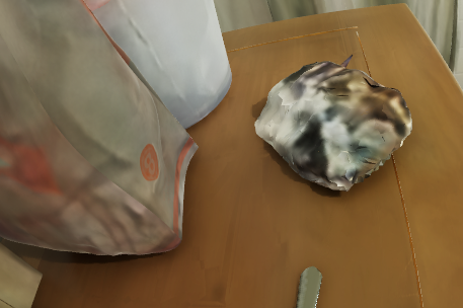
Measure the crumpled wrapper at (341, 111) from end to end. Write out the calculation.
True size ≈ 9.3 cm
Opposite edges: (288, 165), (373, 80)
Apparent size = sqrt((373 - 288)^2 + (165 - 80)^2) = 120 px
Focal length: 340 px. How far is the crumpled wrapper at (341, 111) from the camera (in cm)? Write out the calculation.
Distance from the camera = focal length * true size / apparent size = 340 * 9.3 / 120 = 26.4 cm
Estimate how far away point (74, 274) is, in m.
0.24
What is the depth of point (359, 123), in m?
0.24
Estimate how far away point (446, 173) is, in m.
0.23
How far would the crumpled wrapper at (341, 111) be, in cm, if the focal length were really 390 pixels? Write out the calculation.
Distance from the camera = focal length * true size / apparent size = 390 * 9.3 / 120 = 30.2 cm
